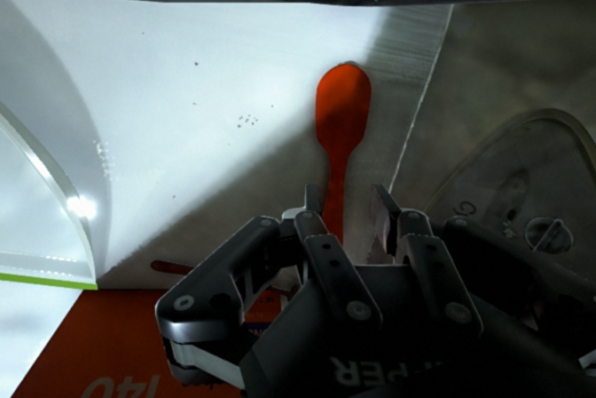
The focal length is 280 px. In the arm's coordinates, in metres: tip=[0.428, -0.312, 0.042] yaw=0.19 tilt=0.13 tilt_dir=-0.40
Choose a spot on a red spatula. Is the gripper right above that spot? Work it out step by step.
Red spatula: pixel (346, 83)
Going straight down, the gripper lands at: (329, 170)
Offset right in the image ~ 0.007 m
Offset up in the image ~ 0.061 m
Image right, in the arm's axes = (cos(yaw), sin(yaw)) = (cos(0.19), sin(0.19)) = (0.982, 0.189)
Image up, in the arm's axes = (-sin(yaw), cos(yaw)) = (-0.189, 0.982)
Move = offset right * image right + offset up * image up = 0.007 * (0.982, 0.189) + 0.061 * (-0.189, 0.982) = (-0.005, 0.061) m
Goal = tip + move = (0.428, -0.312) + (-0.005, 0.061) = (0.423, -0.251) m
Length of the move = sqrt((-0.005)**2 + 0.061**2) = 0.061 m
Lined up (within 0.02 m)? 0.061 >= 0.02, so no
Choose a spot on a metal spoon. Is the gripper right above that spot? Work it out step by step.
Metal spoon: pixel (175, 268)
Going straight down, the gripper lands at: (329, 170)
Offset right in the image ~ -0.121 m
Offset up in the image ~ -0.080 m
Image right, in the arm's axes = (cos(yaw), sin(yaw)) = (cos(0.19), sin(0.19)) = (0.982, 0.189)
Image up, in the arm's axes = (-sin(yaw), cos(yaw)) = (-0.189, 0.982)
Move = offset right * image right + offset up * image up = -0.121 * (0.982, 0.189) + (-0.080) * (-0.189, 0.982) = (-0.104, -0.101) m
Goal = tip + move = (0.428, -0.312) + (-0.104, -0.101) = (0.324, -0.413) m
Length of the move = sqrt((-0.104)**2 + (-0.101)**2) = 0.145 m
Lined up (within 0.02 m)? 0.145 >= 0.02, so no
